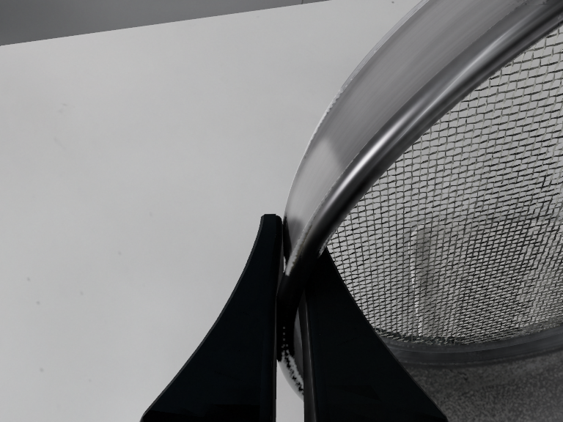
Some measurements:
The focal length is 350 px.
The real-world distance between the silver sieve seen at column 509, row 361 and the surface at column 435, row 75 is approximately 196 millimeters.
From where the picture was taken, the silver sieve seen at column 509, row 361 is about 188 millimeters away.
Between the surface at column 444, row 201 and the surface at column 435, row 75, the object deeper in the scene is the surface at column 444, row 201.
The range from the camera to the surface at column 233, row 388 is 63 millimeters.
Of the surface at column 102, row 42 and the surface at column 498, row 339, the camera is farther from the surface at column 102, row 42.
The surface at column 335, row 39 appears at a camera distance of 424 millimeters.
The camera is separated from the surface at column 365, row 287 by 153 millimeters.
